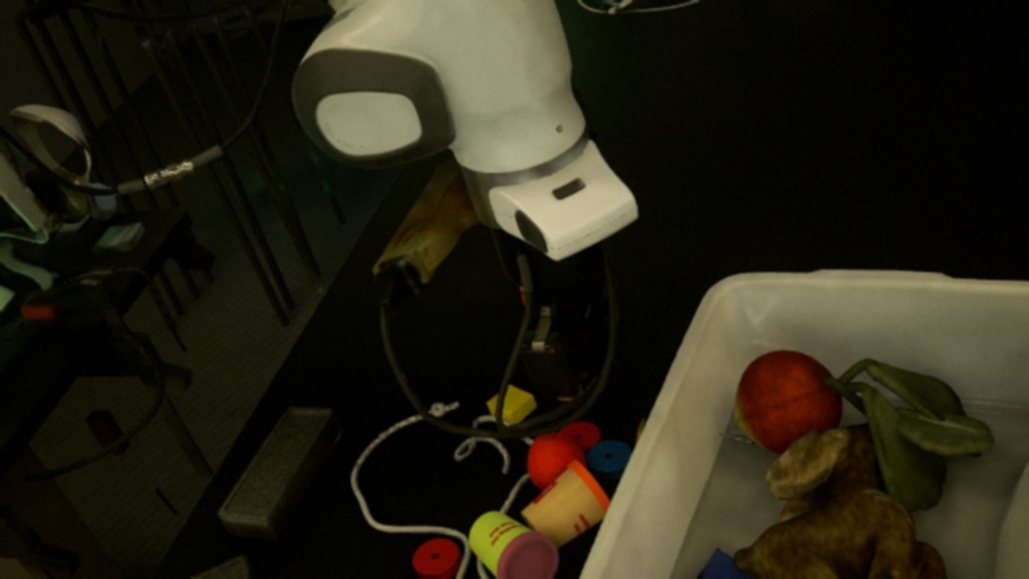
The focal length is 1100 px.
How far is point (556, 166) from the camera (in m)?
0.697
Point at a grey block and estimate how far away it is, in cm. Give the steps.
Location: (314, 433)
Edges: (241, 537), (325, 408)
Size in the image = sqrt((325 - 241)^2 + (537 - 408)^2) = 154 px
True size ≈ 13.1 cm
Depth = focal length * true size / size in the image = 1100 * 13.1 / 154 = 93.6 cm
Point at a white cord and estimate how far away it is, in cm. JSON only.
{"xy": [354, 483], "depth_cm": 91.2}
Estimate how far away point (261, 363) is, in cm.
238.1
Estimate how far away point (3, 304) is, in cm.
105.3
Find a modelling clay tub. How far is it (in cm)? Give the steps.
Location: (488, 535)
Edges: (479, 557), (509, 517)
Size in the image = sqrt((509 - 479)^2 + (557 - 517)^2) = 50 px
True size ≈ 3.5 cm
Depth = focal length * true size / size in the image = 1100 * 3.5 / 50 = 77.0 cm
